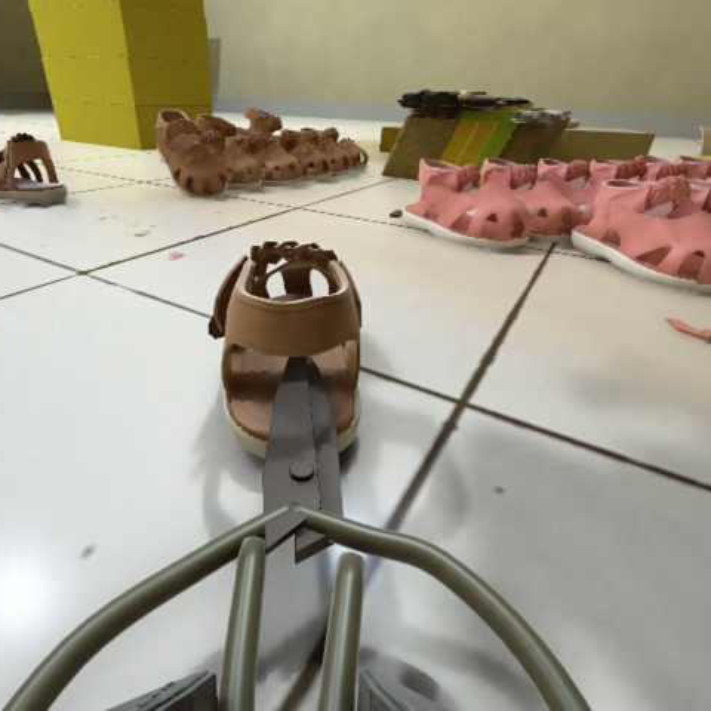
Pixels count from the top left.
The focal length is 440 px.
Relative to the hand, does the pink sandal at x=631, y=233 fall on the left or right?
right

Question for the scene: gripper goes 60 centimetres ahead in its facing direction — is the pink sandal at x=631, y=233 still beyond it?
nope

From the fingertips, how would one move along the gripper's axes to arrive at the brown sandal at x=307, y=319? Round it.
right by 0 centimetres, then up by 5 centimetres, then forward by 8 centimetres

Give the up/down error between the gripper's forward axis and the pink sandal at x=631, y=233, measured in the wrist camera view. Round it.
up by 10 centimetres

